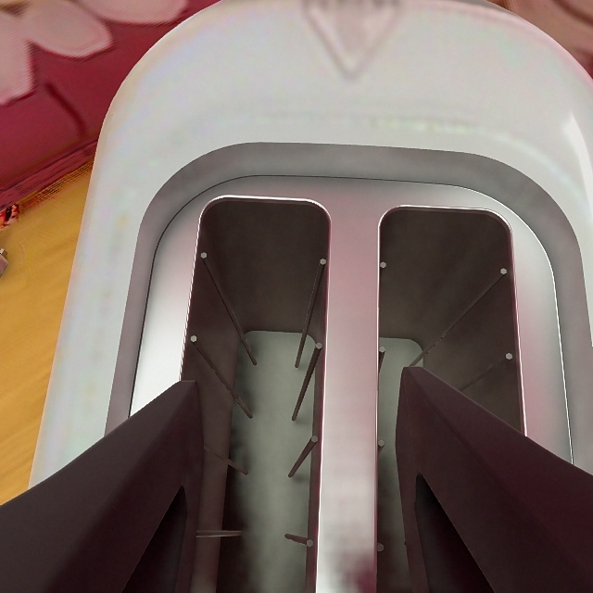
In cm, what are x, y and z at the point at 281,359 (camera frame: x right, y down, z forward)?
(-0.6, 2.5, 24.3)

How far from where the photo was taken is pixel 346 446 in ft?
0.416

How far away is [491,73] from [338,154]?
0.041 metres

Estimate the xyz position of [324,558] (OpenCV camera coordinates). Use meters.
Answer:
(0.005, 0.050, 0.119)

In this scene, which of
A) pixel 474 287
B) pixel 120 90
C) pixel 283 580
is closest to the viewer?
pixel 120 90

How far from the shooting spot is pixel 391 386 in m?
0.239

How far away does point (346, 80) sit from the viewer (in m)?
0.143

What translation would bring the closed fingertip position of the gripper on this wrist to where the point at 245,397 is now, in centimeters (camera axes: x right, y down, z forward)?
(-2.0, 2.2, 14.8)

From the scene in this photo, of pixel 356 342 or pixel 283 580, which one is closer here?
pixel 356 342

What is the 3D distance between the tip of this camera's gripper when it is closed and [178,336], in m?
0.053

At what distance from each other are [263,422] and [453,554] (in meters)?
0.166

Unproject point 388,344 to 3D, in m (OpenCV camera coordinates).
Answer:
(0.037, 0.019, 0.245)

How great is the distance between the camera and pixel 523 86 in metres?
0.143

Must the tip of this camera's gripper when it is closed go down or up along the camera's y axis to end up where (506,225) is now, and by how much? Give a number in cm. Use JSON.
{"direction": "up", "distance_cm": 3.3}

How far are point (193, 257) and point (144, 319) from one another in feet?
0.059

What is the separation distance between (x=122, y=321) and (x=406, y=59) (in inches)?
3.48

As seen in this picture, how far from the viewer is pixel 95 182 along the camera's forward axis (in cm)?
13.9

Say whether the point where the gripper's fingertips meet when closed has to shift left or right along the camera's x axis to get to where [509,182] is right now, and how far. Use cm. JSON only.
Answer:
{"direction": "right", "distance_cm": 4.8}

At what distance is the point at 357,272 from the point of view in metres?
0.140

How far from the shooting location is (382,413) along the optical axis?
9.28 inches

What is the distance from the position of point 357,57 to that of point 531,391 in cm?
8.5

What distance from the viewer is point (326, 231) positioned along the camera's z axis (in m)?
0.154

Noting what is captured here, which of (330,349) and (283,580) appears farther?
(283,580)

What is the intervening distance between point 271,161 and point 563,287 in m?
0.071

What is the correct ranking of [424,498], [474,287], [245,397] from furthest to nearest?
[245,397], [474,287], [424,498]

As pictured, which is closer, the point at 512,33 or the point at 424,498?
the point at 424,498

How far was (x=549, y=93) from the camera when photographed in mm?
142
